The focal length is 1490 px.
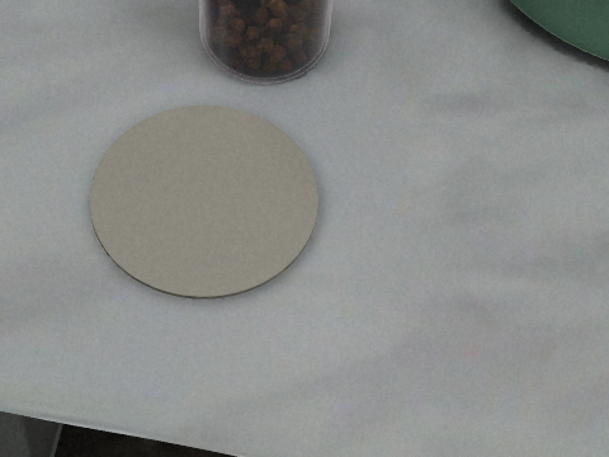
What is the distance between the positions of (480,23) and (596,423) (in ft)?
0.871

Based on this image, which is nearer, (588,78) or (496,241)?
(496,241)

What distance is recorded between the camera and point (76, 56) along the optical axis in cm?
87.5

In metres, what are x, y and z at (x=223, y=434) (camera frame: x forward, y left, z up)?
(0.753, 0.041, -0.104)

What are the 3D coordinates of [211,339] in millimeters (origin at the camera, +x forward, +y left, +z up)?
(781, 49, -58)

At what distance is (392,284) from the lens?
2.635ft

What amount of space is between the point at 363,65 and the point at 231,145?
0.324ft

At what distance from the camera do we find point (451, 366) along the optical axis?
0.779 meters

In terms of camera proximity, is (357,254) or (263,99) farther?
(263,99)

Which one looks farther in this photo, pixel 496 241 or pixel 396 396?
pixel 496 241

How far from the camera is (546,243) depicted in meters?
0.822

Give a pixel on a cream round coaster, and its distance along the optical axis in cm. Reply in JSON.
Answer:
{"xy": [203, 172], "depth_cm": 83.2}

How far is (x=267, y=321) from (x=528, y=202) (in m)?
0.165

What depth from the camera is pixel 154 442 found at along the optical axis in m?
1.524

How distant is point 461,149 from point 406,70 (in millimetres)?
63

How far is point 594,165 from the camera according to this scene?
85.0 cm

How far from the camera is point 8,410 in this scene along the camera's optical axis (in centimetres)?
75.4

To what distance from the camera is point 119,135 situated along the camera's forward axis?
84.7cm
